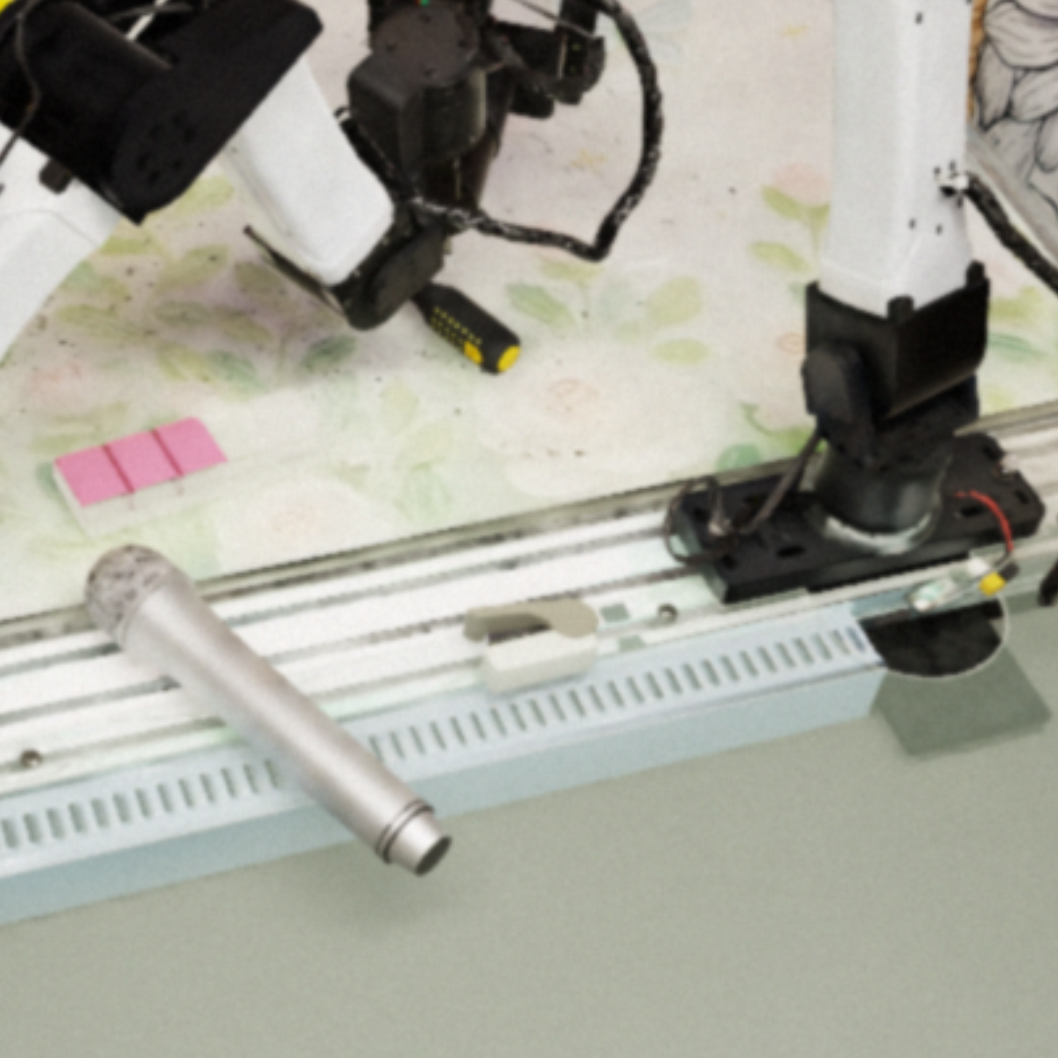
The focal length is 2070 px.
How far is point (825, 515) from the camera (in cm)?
112.2
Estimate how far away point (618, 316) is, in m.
1.264
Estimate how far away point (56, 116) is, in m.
0.876
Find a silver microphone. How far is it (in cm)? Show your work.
Pixel: (132, 586)
Edge pixels: (97, 561), (439, 860)
Size in the image = sqrt((439 - 97)^2 + (860 - 561)^2) = 454 px
Real size: about 23.2 cm
Distance from the camera = focal length * real size / size in the image = 2070 * 23.2 / 454 = 105.8 cm
